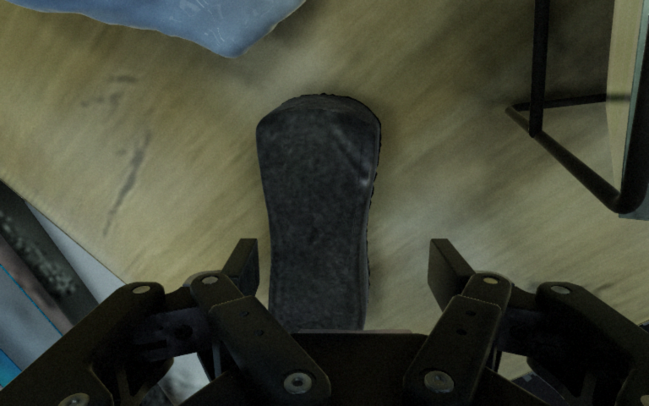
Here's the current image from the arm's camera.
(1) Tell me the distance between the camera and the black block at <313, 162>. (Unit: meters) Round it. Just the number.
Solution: 0.16
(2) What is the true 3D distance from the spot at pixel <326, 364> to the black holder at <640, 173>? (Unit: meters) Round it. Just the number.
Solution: 0.07
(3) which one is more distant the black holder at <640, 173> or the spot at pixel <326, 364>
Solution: spot at pixel <326, 364>
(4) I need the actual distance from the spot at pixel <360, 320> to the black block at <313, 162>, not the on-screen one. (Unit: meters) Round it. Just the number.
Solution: 0.09
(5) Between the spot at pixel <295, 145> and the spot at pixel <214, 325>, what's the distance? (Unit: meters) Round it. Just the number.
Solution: 0.08
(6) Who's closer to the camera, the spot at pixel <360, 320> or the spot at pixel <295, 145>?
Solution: spot at pixel <295, 145>
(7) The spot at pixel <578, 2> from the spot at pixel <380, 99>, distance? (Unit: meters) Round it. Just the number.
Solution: 0.08
